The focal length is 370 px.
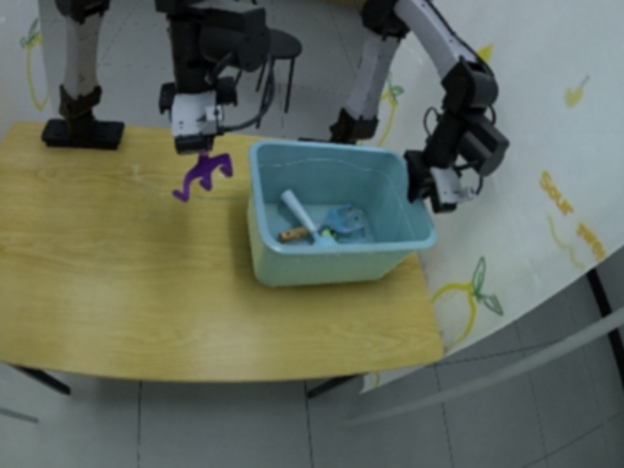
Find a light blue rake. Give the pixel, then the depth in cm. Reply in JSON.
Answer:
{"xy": [318, 241], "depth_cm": 74.4}

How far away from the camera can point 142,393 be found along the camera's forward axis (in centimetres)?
113.1

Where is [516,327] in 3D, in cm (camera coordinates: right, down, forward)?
(110.4, 51.8, 178.4)

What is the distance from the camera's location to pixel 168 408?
1.136 metres

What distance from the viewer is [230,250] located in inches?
28.03

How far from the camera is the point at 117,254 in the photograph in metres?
0.630

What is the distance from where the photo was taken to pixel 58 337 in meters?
0.514

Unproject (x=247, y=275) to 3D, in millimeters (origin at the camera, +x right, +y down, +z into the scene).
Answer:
(-120, 78, 696)

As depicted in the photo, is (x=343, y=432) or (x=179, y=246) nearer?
(x=179, y=246)

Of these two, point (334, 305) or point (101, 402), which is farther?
point (101, 402)

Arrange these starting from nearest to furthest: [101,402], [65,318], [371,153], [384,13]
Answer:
[65,318]
[384,13]
[371,153]
[101,402]

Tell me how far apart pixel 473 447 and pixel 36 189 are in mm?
1793

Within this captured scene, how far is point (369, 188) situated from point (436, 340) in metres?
0.360

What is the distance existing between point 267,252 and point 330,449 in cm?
100.7

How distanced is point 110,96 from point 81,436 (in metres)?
1.746

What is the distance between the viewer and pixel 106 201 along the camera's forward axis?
67.9cm

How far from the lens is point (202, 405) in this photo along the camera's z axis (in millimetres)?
1182

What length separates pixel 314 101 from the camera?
2.289m

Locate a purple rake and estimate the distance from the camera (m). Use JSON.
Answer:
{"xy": [204, 159], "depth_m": 0.499}
